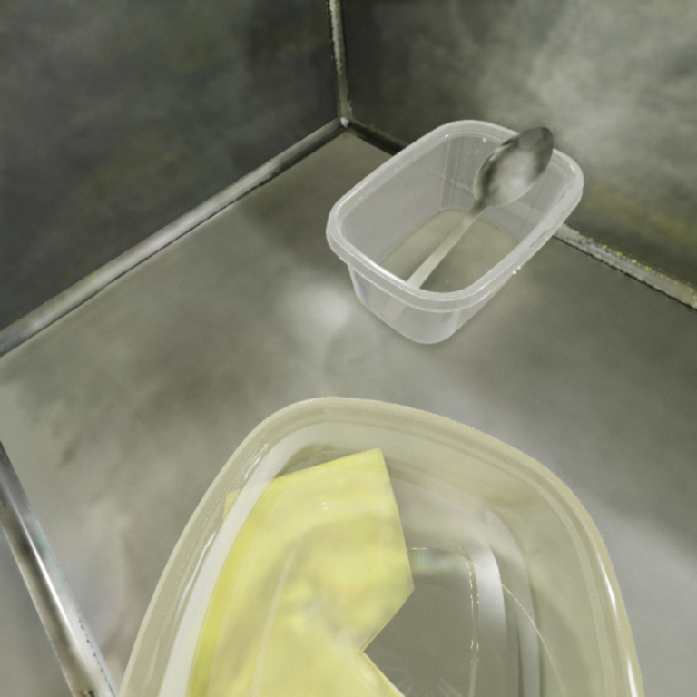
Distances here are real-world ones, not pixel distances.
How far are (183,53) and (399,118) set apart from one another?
0.577 feet

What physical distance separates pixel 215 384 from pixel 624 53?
11.92 inches

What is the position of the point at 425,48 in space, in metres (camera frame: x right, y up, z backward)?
(0.056, 0.221, -0.273)

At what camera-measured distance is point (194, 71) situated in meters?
0.26

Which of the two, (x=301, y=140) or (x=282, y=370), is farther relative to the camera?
(x=301, y=140)

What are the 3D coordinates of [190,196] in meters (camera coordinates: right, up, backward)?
(-0.133, 0.128, -0.312)

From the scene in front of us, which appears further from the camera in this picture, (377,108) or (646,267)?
(377,108)

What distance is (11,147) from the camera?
21.8cm

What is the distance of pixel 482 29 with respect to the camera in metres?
0.24

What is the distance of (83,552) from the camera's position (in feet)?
0.67

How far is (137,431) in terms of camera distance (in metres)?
0.24

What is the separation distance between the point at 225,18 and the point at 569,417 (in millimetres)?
347

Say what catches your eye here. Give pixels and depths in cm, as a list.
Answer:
- steel spoon (495,181): 23.9 cm
- clear plastic container (397,196): 26.5 cm

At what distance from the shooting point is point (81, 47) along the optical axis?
21.5cm

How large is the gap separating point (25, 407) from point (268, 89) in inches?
11.82

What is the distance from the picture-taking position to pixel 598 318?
9.90 inches

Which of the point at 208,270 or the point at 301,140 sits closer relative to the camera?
the point at 208,270

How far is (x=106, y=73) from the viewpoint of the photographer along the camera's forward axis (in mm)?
229
